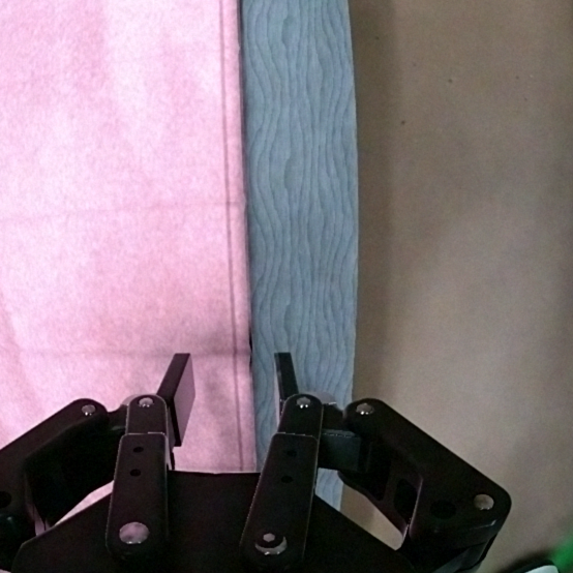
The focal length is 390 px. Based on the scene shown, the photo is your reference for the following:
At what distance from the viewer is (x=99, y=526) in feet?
0.217

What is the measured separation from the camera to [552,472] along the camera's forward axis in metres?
0.347

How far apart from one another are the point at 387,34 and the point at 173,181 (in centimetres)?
18.7

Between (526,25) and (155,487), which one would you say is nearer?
(155,487)

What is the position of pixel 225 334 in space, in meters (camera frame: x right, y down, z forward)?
(-0.027, 0.022, 0.175)

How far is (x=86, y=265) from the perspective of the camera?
162 millimetres

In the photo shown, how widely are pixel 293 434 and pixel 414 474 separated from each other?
0.033 meters

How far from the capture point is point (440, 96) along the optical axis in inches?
9.38

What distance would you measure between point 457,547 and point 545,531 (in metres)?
0.526

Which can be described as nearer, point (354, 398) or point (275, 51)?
point (275, 51)

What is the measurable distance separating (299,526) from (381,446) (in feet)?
0.136

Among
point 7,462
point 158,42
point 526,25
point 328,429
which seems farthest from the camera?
point 526,25

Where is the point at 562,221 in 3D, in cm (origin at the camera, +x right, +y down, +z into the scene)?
(22.9, -5.2, 26.8)

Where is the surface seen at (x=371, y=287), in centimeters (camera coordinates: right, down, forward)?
(6.0, 0.0, 27.1)

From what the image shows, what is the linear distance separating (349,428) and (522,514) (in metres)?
0.439

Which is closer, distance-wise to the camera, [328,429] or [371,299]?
[328,429]

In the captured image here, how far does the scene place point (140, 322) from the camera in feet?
0.559

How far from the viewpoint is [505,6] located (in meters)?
0.219

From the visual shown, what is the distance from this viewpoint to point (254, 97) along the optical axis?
0.152 metres

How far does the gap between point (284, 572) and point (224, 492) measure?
2.8 centimetres

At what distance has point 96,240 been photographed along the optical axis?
159 mm

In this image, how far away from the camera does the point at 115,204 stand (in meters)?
0.156

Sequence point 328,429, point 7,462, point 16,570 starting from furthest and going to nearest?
point 328,429, point 7,462, point 16,570
